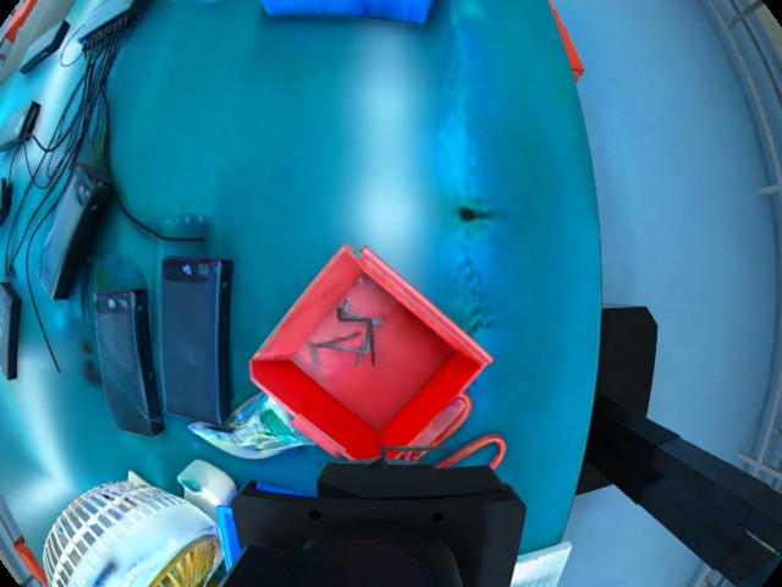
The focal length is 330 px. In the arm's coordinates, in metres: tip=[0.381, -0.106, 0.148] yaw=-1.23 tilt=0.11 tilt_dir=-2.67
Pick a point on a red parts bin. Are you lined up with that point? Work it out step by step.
Red parts bin: pixel (308, 378)
Spot straight below the gripper: (383, 415)
Offset right in the image: about -0.064 m
Offset up in the image: about 0.035 m
Image right, in the arm's axes = (cos(yaw), sin(yaw)) = (cos(-1.23), sin(-1.23)) = (0.334, -0.942)
Image up, in the arm's axes = (-sin(yaw), cos(yaw)) = (0.942, 0.334)
Move = offset right * image right + offset up * image up = -0.064 * (0.334, -0.942) + 0.035 * (0.942, 0.334) = (0.012, 0.072) m
Target = tip + move = (0.381, -0.106) + (0.012, 0.072) = (0.393, -0.034) m
Length of the move = sqrt(0.012^2 + 0.072^2) = 0.073 m
Lined up (within 0.02 m)? 0.073 >= 0.02, so no
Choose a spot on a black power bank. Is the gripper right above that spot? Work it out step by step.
Black power bank: pixel (115, 358)
Spot straight below the gripper: (383, 415)
Offset right in the image: about -0.276 m
Offset up in the image: about 0.041 m
Image right, in the arm's axes = (cos(yaw), sin(yaw)) = (cos(-1.23), sin(-1.23)) = (0.334, -0.942)
Image up, in the arm's axes = (-sin(yaw), cos(yaw)) = (0.942, 0.334)
Move = offset right * image right + offset up * image up = -0.276 * (0.334, -0.942) + 0.041 * (0.942, 0.334) = (-0.054, 0.274) m
Target = tip + move = (0.381, -0.106) + (-0.054, 0.274) = (0.327, 0.168) m
Length of the move = sqrt((-0.054)^2 + 0.274^2) = 0.279 m
Lined up (within 0.02 m)? 0.279 >= 0.02, so no
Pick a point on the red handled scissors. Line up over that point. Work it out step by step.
Red handled scissors: pixel (462, 453)
Spot straight below the gripper: (383, 415)
Offset right in the image: about 0.072 m
Offset up in the image: about -0.040 m
Image right, in the arm's axes = (cos(yaw), sin(yaw)) = (cos(-1.23), sin(-1.23)) = (0.334, -0.942)
Image up, in the arm's axes = (-sin(yaw), cos(yaw)) = (0.942, 0.334)
Move = offset right * image right + offset up * image up = 0.072 * (0.334, -0.942) + (-0.040) * (0.942, 0.334) = (-0.014, -0.081) m
Target = tip + move = (0.381, -0.106) + (-0.014, -0.081) = (0.367, -0.187) m
Length of the move = sqrt((-0.014)^2 + (-0.081)^2) = 0.082 m
Lined up before the move (within 0.02 m)? 0.082 >= 0.02, so no
